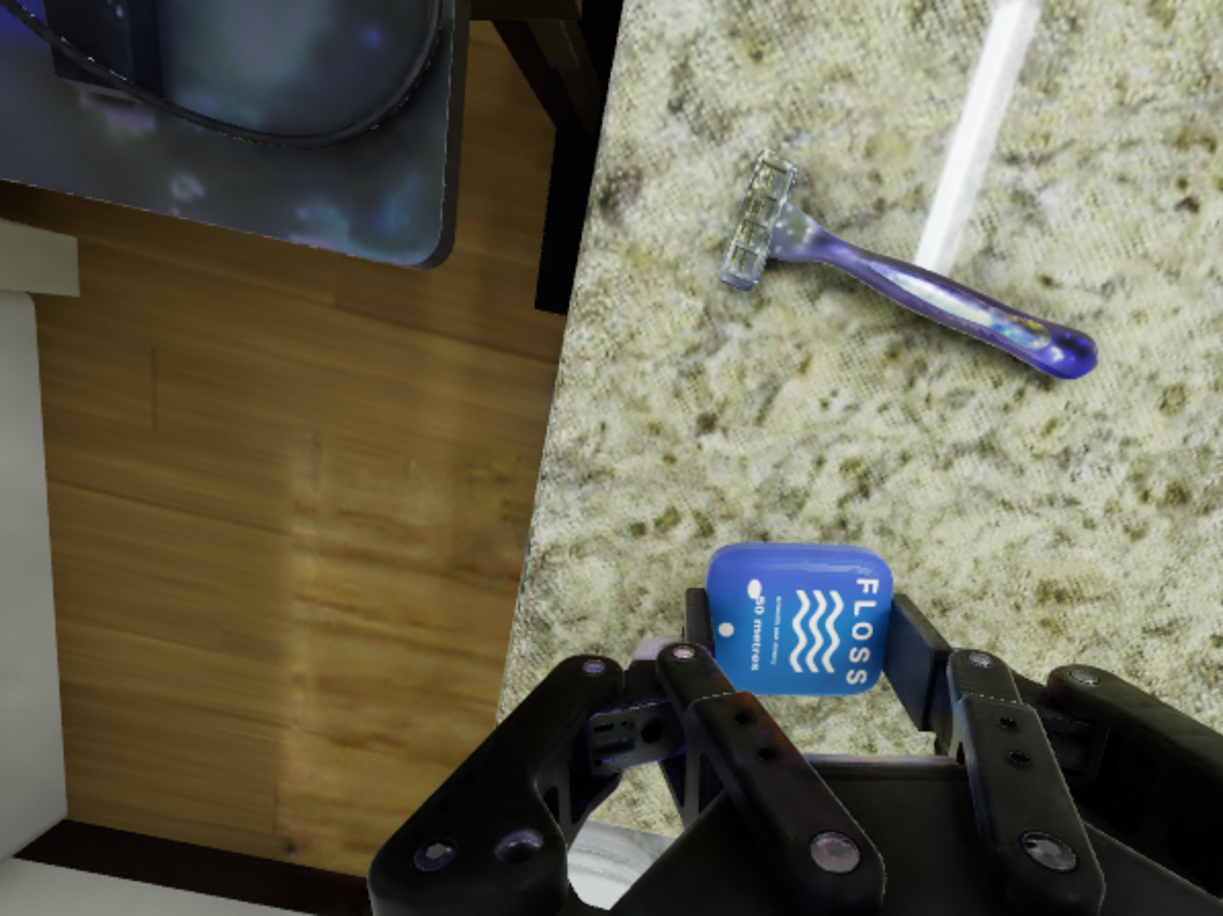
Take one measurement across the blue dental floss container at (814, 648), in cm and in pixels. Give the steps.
True span ≈ 4.4 cm
Edges: (795, 696), (800, 543)
Span in the image = √((800 - 795)² + (696 - 543)²) = 153 px
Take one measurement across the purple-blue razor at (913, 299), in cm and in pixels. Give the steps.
True span ≈ 11.9 cm
Edges: (739, 213), (1071, 378)
Span in the image = √((1071 - 739)² + (378 - 213)²) = 371 px
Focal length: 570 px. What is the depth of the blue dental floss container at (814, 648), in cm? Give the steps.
Distance from the camera = focal length × true span / span in the image = 570 × 4.4 / 153 = 16.4 cm
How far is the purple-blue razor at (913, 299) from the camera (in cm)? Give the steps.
Distance from the camera = focal length × true span / span in the image = 570 × 11.9 / 371 = 18.3 cm
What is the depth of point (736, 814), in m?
0.082
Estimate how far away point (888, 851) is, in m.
0.076
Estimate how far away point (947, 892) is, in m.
0.071
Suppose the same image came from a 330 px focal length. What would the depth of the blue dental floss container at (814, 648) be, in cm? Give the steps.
Distance from the camera = focal length × true span / span in the image = 330 × 4.4 / 153 = 9.5 cm
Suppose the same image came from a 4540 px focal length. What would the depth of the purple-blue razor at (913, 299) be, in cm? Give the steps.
Distance from the camera = focal length × true span / span in the image = 4540 × 11.9 / 371 = 145.6 cm
